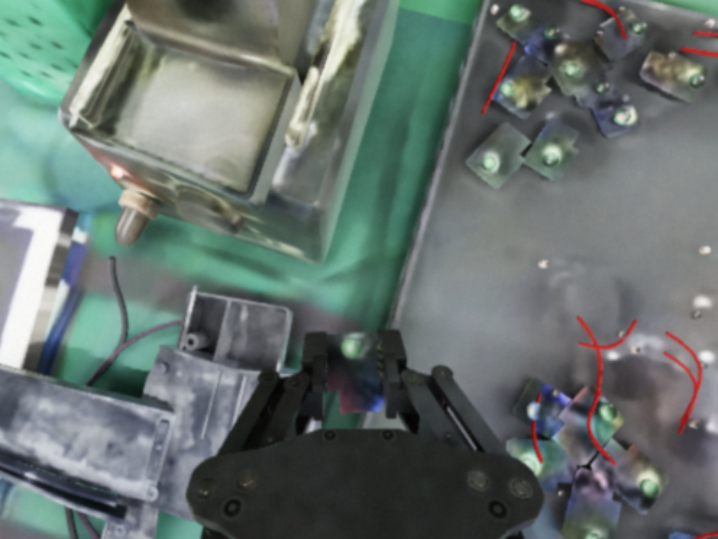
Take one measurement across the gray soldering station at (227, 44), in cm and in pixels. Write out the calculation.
Actual size ≈ 12.1 cm
Opposite edges: (100, 22), (382, 72)
Size in pixels = √((382 − 100)² + (72 − 22)²) = 286 px
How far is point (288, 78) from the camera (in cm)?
14.6
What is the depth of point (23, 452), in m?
0.20
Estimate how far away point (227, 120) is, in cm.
15.2
